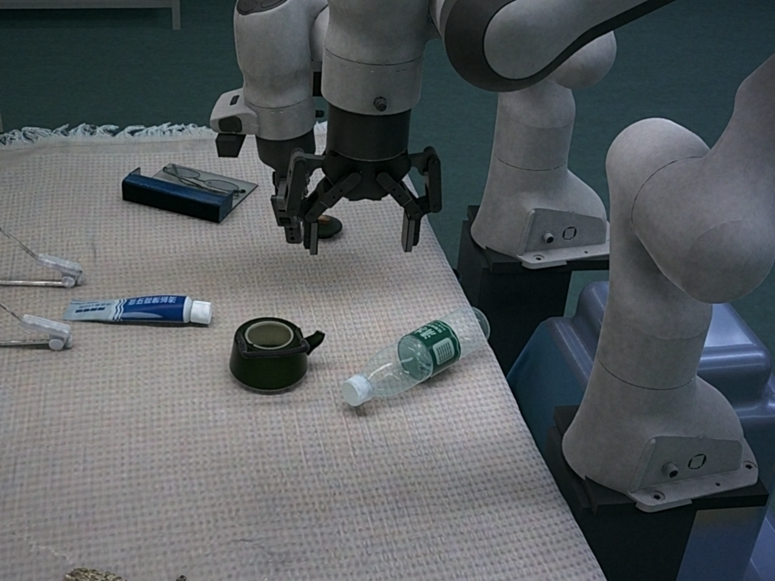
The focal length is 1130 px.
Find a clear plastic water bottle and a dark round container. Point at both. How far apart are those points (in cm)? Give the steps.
Clear plastic water bottle: at (430, 340), depth ~ 140.4 cm
Dark round container: at (264, 356), depth ~ 132.3 cm
Gap across the image ~ 19.7 cm
Depth gap = 140.4 - 132.3 = 8.1 cm
Distance = sqrt(gap across the image**2 + depth gap**2) = sqrt(19.7**2 + 8.1**2) = 21.3 cm
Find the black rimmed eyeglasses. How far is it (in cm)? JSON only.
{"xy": [172, 172], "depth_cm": 180.4}
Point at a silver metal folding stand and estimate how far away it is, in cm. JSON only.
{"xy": [45, 325], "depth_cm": 140.8}
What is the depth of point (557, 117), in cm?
157.7
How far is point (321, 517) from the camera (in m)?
1.219
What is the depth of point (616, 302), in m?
1.187
